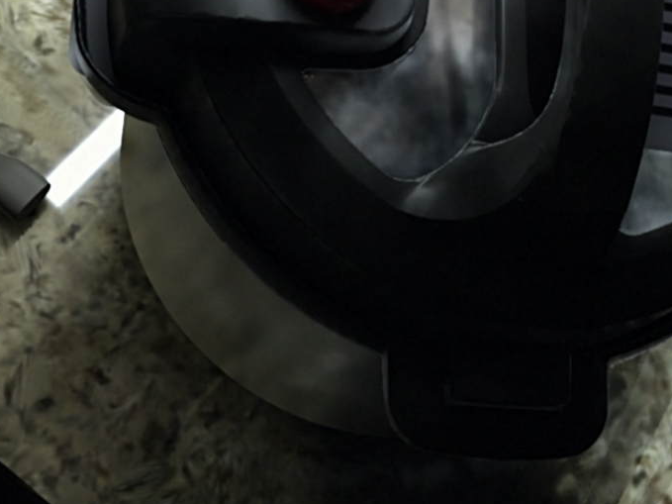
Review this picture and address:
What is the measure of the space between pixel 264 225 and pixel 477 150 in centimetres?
6.9

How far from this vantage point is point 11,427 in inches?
21.27

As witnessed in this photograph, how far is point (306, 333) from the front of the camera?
408mm

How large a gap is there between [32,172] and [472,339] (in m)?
0.25

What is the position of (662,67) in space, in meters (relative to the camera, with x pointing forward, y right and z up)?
(0.386, 0.101, 0.057)

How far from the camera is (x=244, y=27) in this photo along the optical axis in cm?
35.2

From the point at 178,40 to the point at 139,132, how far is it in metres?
0.08

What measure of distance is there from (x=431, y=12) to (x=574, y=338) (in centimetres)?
10.8

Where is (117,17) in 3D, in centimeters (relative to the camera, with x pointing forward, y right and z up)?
(37.8, -6.4, 6.9)

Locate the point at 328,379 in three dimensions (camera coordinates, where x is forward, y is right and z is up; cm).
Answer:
(44.7, -0.3, -4.6)

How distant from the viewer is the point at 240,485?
0.55m

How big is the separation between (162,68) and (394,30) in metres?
0.07

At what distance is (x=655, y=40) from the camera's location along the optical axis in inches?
13.17

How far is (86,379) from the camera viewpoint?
0.55 metres

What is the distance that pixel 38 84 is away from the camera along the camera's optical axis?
0.58 m

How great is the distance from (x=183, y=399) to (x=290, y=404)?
0.07 meters

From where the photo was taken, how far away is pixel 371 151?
35.9cm

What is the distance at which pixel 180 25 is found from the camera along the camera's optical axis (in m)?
0.36
